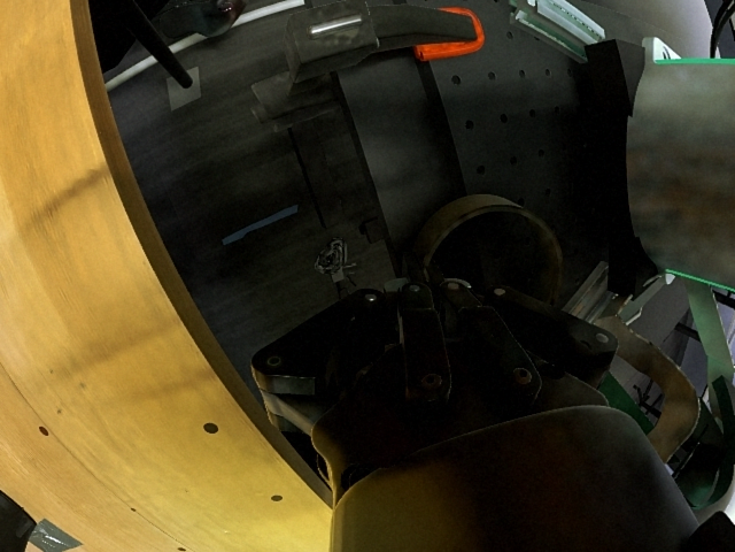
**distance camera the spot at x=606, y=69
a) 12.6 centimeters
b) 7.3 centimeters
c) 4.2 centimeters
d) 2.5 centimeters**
a

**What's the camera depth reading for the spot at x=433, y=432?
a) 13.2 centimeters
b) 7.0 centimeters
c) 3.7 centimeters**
b

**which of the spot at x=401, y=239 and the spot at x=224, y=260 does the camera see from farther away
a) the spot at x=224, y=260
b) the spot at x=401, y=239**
a

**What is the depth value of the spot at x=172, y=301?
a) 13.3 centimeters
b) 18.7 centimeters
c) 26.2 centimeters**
a

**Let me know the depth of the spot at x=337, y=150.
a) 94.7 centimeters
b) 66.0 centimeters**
a

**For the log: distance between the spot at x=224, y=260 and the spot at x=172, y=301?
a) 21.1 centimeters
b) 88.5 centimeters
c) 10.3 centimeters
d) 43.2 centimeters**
b

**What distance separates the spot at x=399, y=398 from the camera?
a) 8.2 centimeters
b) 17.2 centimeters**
a

